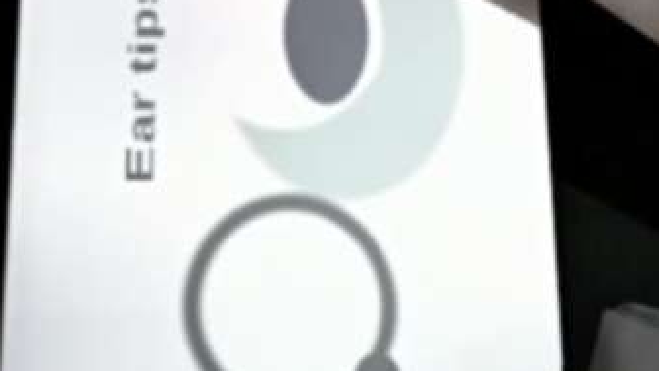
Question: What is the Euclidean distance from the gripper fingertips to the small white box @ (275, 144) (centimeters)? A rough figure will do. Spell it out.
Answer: Two centimetres

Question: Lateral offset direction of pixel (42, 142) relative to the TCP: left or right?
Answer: Left

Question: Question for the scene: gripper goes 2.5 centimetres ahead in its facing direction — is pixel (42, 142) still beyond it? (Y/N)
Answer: N

